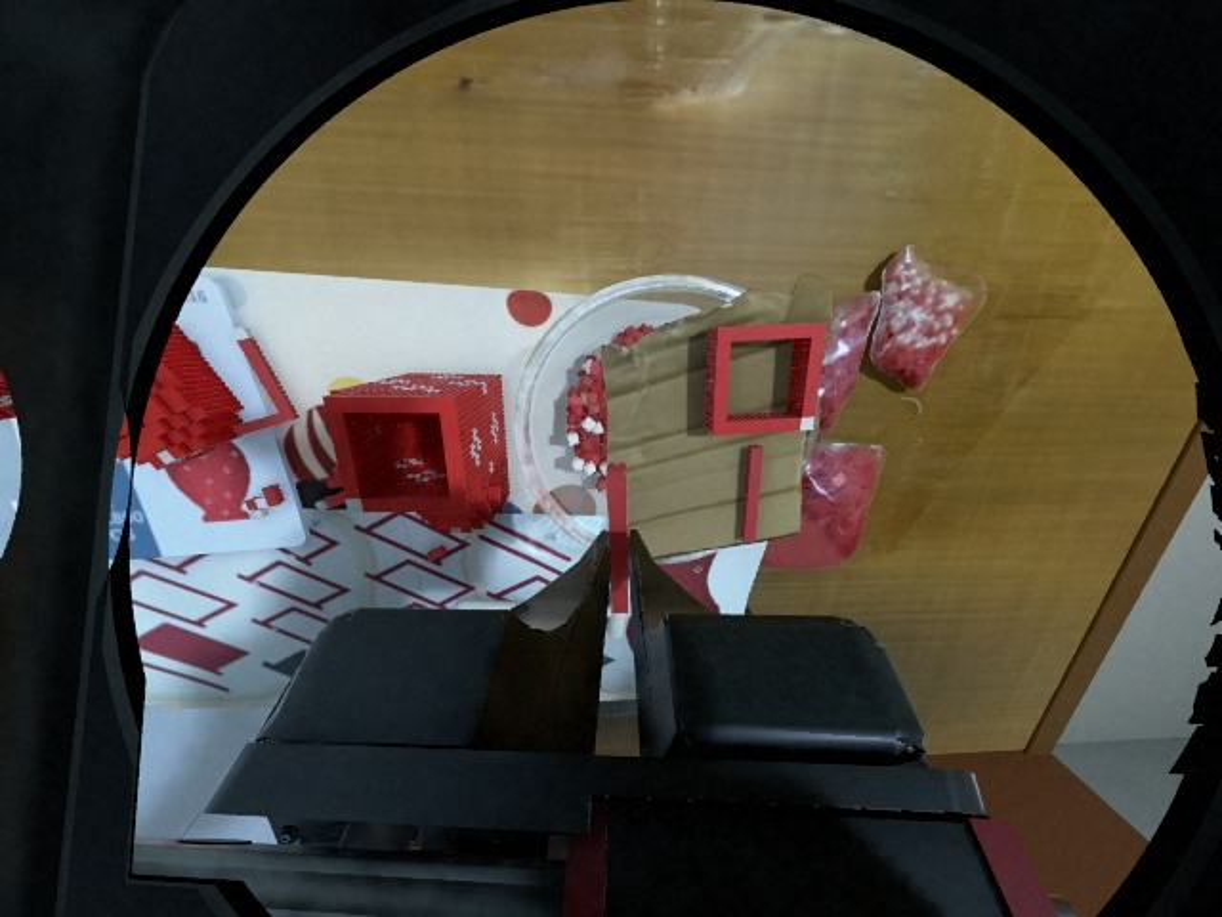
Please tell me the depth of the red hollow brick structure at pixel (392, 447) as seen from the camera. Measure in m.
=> 0.221m
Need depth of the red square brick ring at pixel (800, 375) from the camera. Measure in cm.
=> 20.1cm
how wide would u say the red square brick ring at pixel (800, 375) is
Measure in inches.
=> 2.3in
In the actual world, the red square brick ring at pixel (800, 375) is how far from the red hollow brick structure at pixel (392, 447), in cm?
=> 23.5cm
